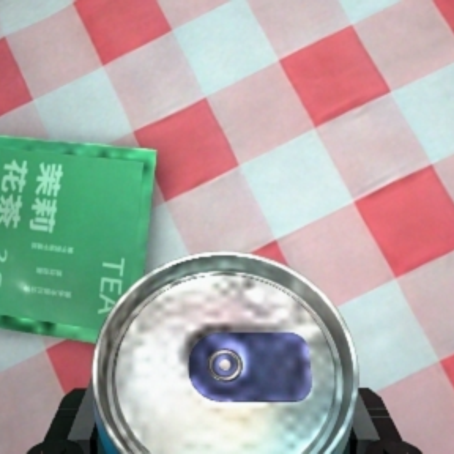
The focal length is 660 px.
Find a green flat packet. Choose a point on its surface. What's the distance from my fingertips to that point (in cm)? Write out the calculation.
Where the fingertips would meet: at (221, 405), depth ≈ 18.1 cm
Green flat packet: at (70, 230), depth ≈ 31.6 cm
Ahead = object depth - fingertip depth = 31.6 - 18.1 = 13.5 cm
Right of the fingertips ≈ -7.1 cm
Down from the fingertips ≈ -4.7 cm
Distance = √(ahead² + right² + down²) = √(13.5² + (-7.1)² + (-4.7)²) = 16.0 cm
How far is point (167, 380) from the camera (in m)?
0.134
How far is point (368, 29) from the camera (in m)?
0.327
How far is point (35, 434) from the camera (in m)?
0.308
